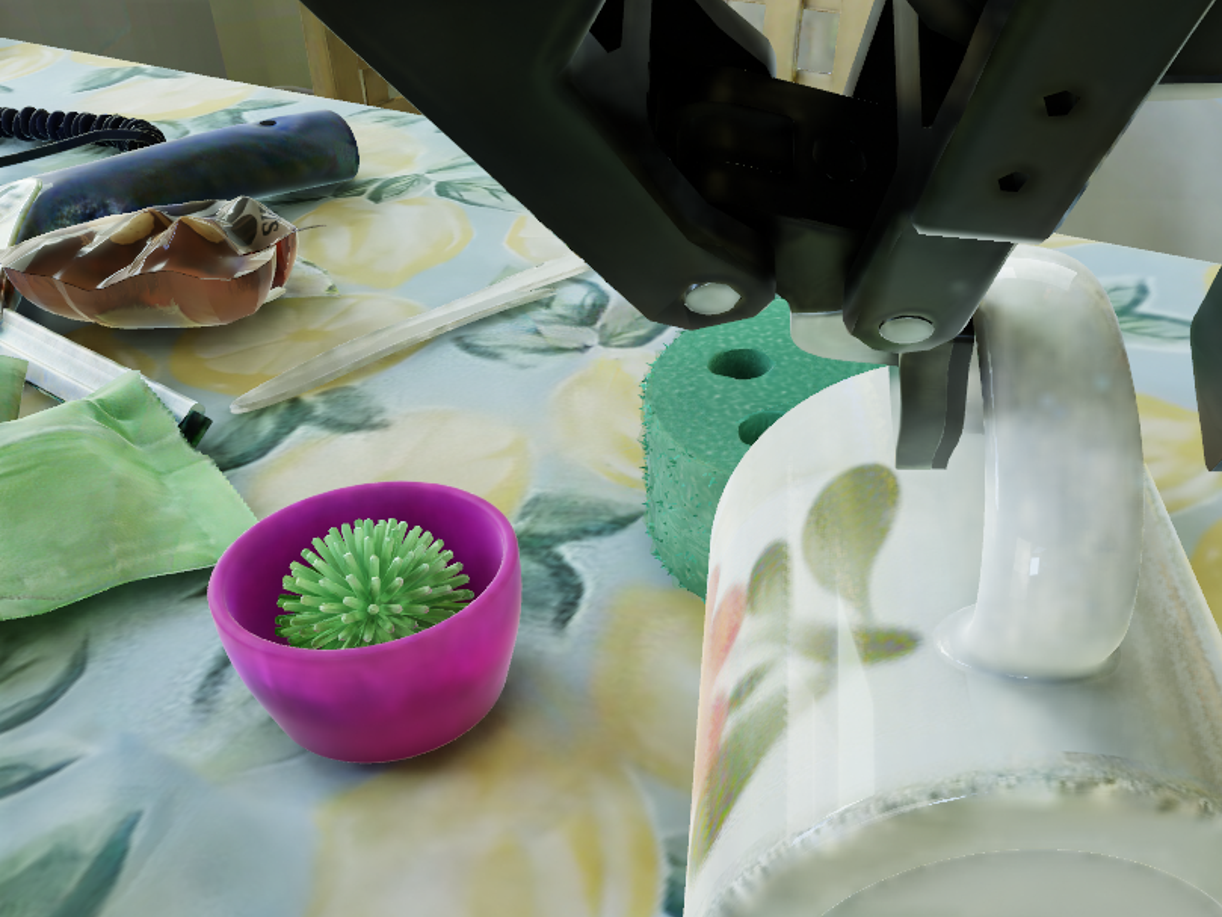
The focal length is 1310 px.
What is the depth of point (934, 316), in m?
0.121
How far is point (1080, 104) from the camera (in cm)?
8.6
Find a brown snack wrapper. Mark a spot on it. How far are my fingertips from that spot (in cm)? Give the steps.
Where the fingertips would meet: at (1068, 406), depth ~ 16.9 cm
Brown snack wrapper: at (148, 277), depth ~ 38.4 cm
Ahead = object depth - fingertip depth = 38.4 - 16.9 = 21.5 cm
Right of the fingertips ~ -22.2 cm
Down from the fingertips ~ -5.4 cm
Straight-line distance = sqrt(ahead**2 + right**2 + down**2) = sqrt(21.5**2 + (-22.2)**2 + (-5.4)**2) = 31.4 cm
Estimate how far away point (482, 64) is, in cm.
8.9
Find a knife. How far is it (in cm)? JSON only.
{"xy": [385, 336], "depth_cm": 40.5}
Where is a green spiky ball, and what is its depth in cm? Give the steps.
Position in the image: (399, 592)
Edge pixels: (284, 607), (451, 558)
Apparent span = sqrt((451 - 284)**2 + (607 - 558)**2) = 174 px
Real span ~ 3.3 cm
Distance = focal length * real span / apparent span = 1310 * 3.3 / 174 = 24.8 cm
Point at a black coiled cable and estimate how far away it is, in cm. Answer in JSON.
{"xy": [80, 130], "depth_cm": 55.7}
